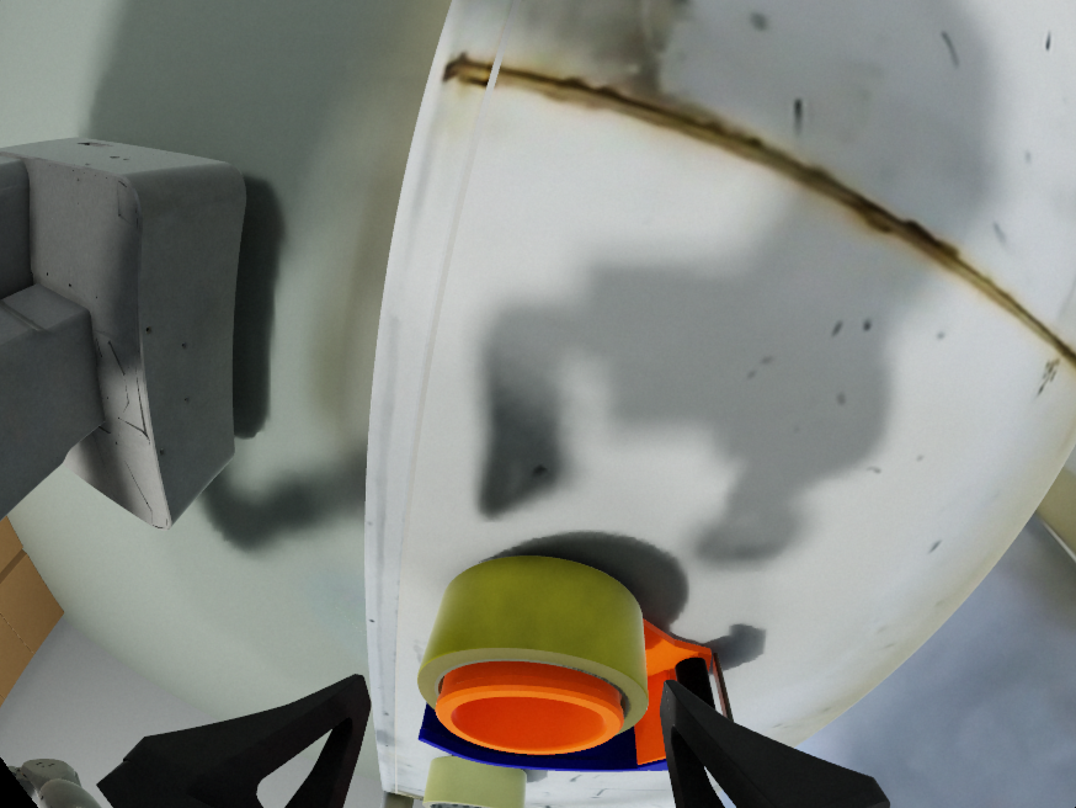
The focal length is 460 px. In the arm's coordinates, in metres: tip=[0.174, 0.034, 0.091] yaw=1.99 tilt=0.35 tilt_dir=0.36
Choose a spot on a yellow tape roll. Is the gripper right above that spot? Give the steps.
Yellow tape roll: pixel (590, 621)
Where the gripper would land: (525, 542)
Offset right in the image: about 0.025 m
Offset up in the image: about -0.010 m
Image right, in the arm's axes = (cos(yaw), sin(yaw)) = (cos(1.99), sin(1.99)) = (-0.407, 0.913)
Image up, in the arm's axes = (-sin(yaw), cos(yaw)) = (-0.913, -0.407)
Move = offset right * image right + offset up * image up = 0.025 * (-0.407, 0.913) + (-0.010) * (-0.913, -0.407) = (-0.001, 0.027) m
Target = tip + move = (0.174, 0.034) + (-0.001, 0.027) = (0.173, 0.061) m
Length of the move = sqrt((-0.001)^2 + 0.027^2) = 0.027 m
Lined up (within 0.02 m)? 0.027 >= 0.02, so no
